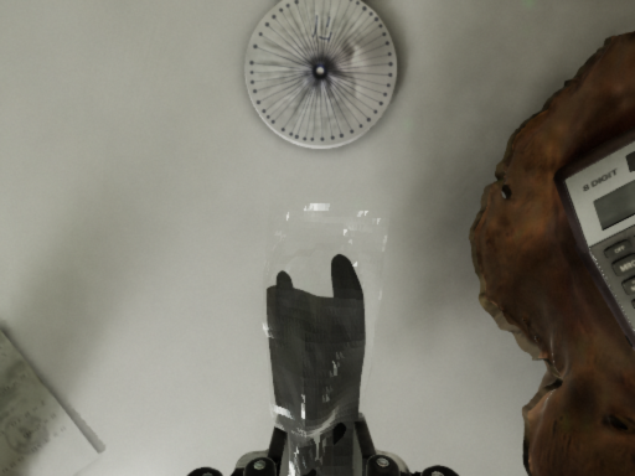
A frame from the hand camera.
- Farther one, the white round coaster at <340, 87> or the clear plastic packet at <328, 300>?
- the white round coaster
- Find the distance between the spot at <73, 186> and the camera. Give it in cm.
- approximately 20.9 centimetres
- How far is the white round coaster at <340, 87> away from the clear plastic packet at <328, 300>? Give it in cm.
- approximately 14.9 centimetres
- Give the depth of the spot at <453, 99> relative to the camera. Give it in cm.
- approximately 20.3 centimetres
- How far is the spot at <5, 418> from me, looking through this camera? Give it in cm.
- approximately 21.9 centimetres
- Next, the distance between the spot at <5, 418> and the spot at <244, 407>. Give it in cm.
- approximately 18.2 centimetres
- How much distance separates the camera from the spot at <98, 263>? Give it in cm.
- approximately 21.2 centimetres
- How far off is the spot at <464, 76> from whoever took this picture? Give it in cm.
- approximately 20.2 centimetres
